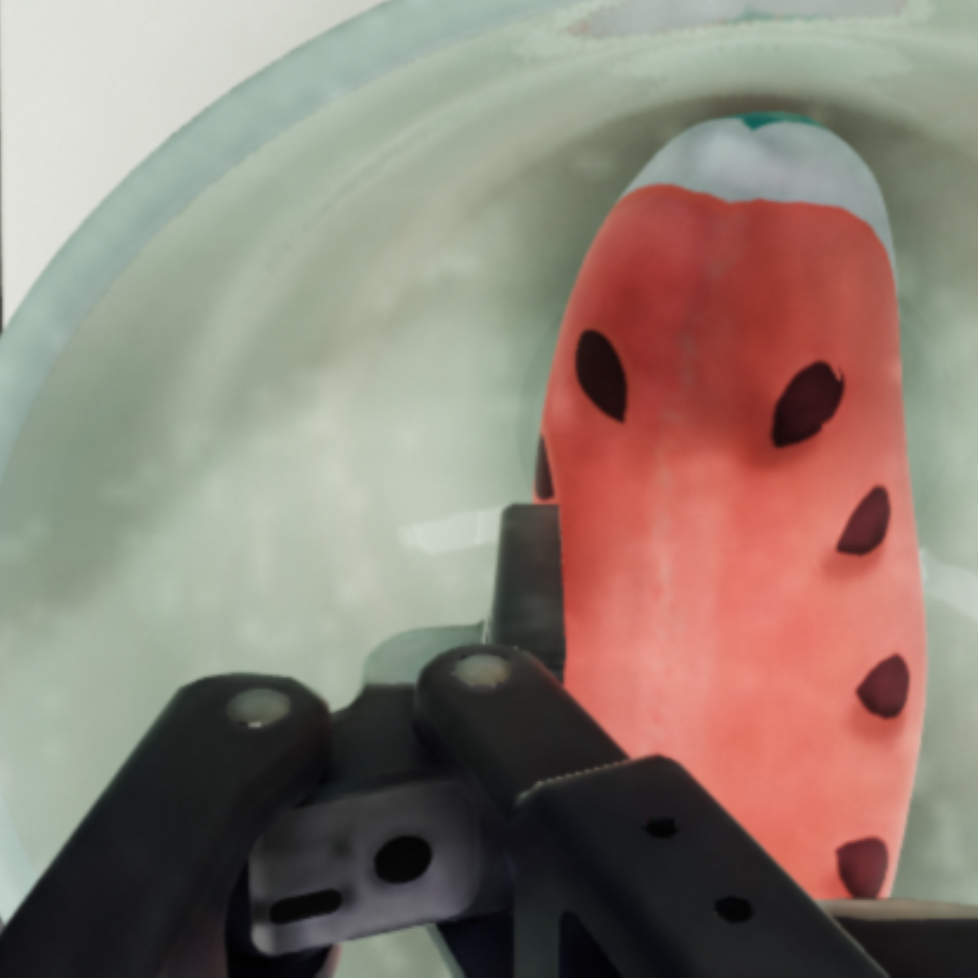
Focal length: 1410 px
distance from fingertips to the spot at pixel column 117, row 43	4.6in.
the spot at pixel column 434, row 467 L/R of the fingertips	Left.
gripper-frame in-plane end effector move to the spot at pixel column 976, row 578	Right 1.2in; down 0.7in.
